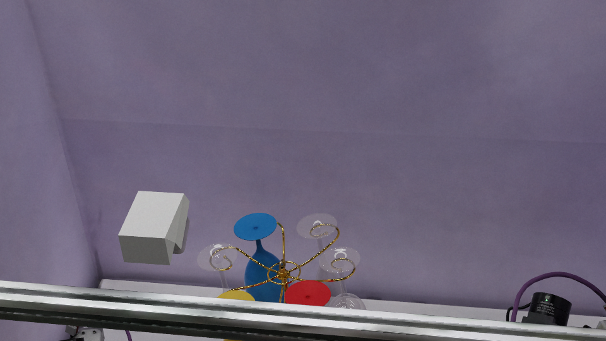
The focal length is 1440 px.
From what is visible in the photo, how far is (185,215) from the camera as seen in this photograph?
4.938 feet

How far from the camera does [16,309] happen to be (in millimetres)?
1507

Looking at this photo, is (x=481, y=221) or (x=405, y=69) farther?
(x=481, y=221)

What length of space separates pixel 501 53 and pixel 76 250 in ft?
3.164

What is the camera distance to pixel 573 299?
107.32 inches

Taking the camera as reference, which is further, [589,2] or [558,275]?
[589,2]

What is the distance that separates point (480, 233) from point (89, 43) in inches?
31.26

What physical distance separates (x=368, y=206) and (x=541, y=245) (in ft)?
1.072

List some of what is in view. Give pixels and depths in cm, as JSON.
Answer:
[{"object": "blue wine glass", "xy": [261, 229], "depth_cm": 249.6}, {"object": "clear wine glass", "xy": [214, 260], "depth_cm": 244.4}]

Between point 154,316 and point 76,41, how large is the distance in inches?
48.24

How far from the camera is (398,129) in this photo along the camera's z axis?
2.564 meters

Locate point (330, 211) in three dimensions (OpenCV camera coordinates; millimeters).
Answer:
(52, 77, 2721)

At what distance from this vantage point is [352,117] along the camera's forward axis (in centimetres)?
257.0

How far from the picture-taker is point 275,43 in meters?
2.503

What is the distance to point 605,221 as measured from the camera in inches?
102.17

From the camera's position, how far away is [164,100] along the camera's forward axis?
8.649 feet

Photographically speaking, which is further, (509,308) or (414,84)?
(414,84)

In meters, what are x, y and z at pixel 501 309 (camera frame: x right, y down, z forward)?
(0.383, 0.267, 2.783)
